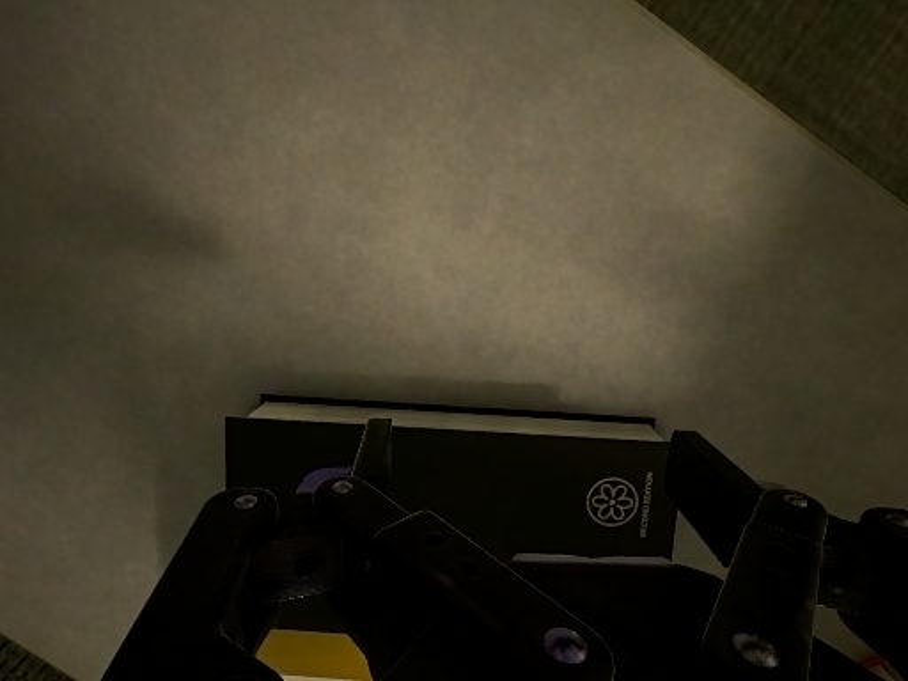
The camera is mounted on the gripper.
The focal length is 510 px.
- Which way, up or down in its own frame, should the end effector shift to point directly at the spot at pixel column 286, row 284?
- up
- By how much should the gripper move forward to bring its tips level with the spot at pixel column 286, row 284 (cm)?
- ~15.2 cm
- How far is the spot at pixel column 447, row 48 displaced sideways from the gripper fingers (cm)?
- left by 2.2 cm
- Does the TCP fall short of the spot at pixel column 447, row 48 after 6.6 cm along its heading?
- yep
